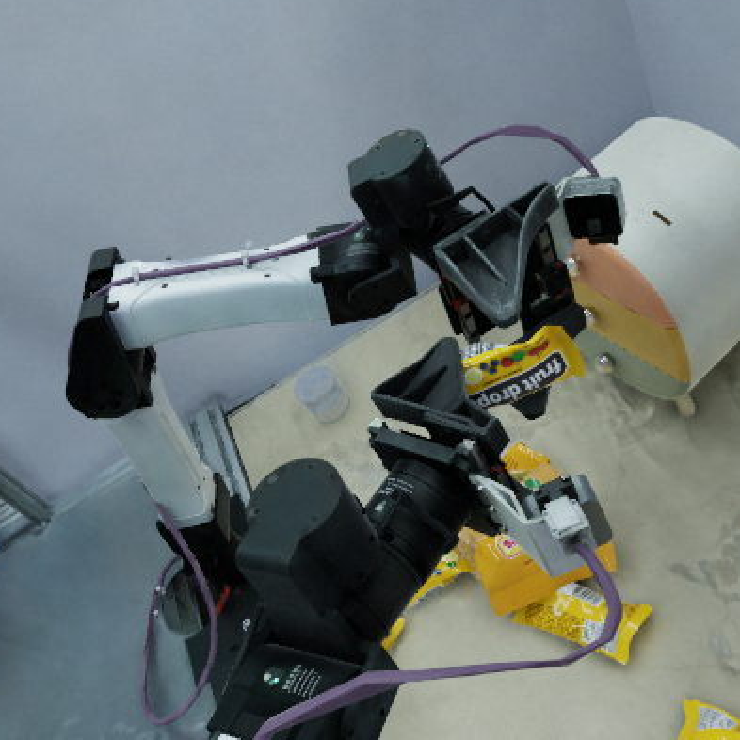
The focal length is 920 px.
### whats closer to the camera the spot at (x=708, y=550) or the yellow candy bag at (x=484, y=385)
The yellow candy bag at (x=484, y=385).

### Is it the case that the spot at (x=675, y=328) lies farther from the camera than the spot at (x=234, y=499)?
No.

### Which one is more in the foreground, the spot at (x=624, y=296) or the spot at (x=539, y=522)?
The spot at (x=539, y=522).

